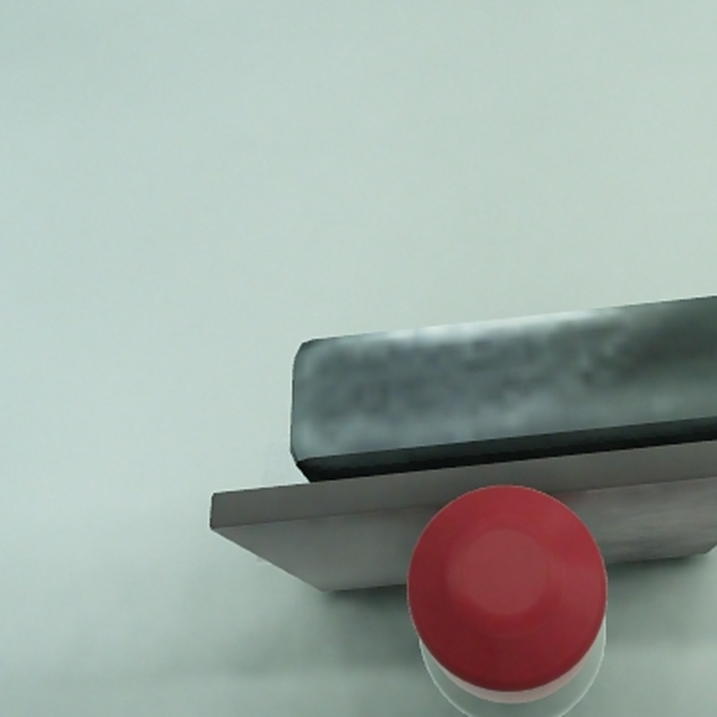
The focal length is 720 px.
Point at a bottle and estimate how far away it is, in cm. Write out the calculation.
Position in the image: (483, 617)
Edges: (408, 601), (607, 601)
Apparent span = 607 - 408 = 199 px
Real span ≈ 4.6 cm
Distance = focal length * real span / apparent span = 720 * 4.6 / 199 = 16.6 cm
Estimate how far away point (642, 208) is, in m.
0.41
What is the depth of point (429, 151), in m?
0.45
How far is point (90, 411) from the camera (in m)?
0.38
